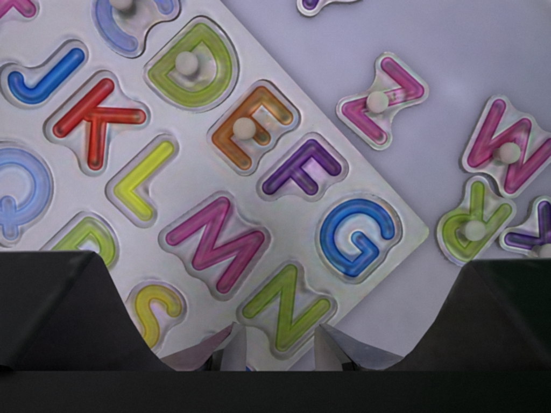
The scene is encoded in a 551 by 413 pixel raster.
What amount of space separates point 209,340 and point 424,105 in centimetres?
16.8

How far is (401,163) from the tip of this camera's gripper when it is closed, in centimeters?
11.7

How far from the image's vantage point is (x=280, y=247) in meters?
0.199

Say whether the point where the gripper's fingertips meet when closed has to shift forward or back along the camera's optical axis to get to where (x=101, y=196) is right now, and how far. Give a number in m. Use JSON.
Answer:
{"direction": "forward", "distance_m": 0.056}

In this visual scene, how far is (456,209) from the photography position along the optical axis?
8.10 inches

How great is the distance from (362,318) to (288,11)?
17.0cm

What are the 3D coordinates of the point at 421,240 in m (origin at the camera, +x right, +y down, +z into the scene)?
(0.078, 0.018, 0.203)

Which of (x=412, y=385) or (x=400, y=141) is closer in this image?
(x=412, y=385)

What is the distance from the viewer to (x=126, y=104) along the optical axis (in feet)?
0.630

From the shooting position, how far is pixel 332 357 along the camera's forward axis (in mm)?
93

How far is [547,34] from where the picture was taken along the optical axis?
8.10 inches

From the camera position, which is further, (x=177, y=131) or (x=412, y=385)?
(x=177, y=131)

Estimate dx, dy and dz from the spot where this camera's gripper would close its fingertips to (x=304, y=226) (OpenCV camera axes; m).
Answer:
(0.014, -0.030, 0.063)

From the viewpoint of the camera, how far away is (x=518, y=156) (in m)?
0.195

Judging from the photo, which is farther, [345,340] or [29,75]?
[29,75]

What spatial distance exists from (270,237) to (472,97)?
134mm

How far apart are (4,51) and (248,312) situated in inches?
7.01

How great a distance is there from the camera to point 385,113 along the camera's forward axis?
20.0cm

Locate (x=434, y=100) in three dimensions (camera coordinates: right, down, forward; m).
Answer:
(0.086, -0.058, 0.205)

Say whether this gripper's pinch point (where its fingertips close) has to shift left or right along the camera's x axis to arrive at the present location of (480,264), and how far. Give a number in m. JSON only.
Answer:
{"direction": "right", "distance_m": 0.016}

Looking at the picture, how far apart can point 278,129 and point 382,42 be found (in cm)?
7.3

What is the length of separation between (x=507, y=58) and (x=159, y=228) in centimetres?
20.8

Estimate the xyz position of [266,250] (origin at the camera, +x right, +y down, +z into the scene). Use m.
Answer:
(-0.005, 0.023, 0.198)

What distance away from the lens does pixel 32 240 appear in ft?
0.627

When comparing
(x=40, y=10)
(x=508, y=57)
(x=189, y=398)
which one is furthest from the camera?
(x=508, y=57)

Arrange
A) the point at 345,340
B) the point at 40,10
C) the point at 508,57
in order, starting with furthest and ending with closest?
1. the point at 508,57
2. the point at 40,10
3. the point at 345,340

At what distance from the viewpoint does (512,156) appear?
0.194 metres
